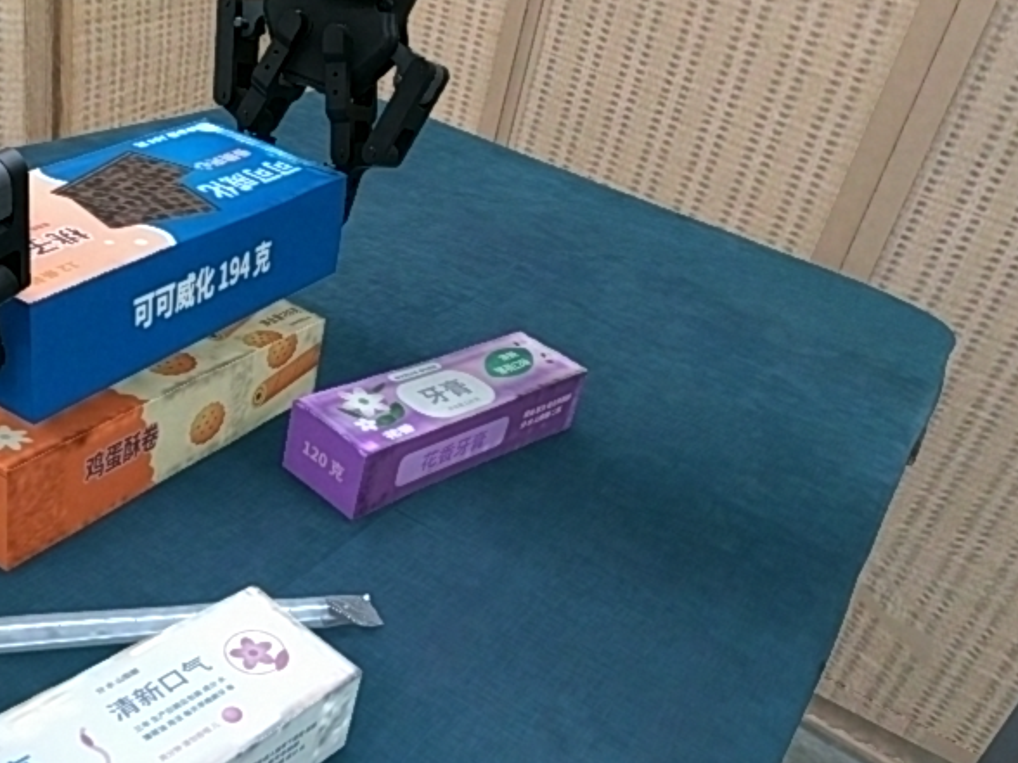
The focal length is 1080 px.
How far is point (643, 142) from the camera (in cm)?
148.8
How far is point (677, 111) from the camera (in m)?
1.443
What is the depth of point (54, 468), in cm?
45.7
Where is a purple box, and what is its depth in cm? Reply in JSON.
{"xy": [409, 409], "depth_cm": 56.4}
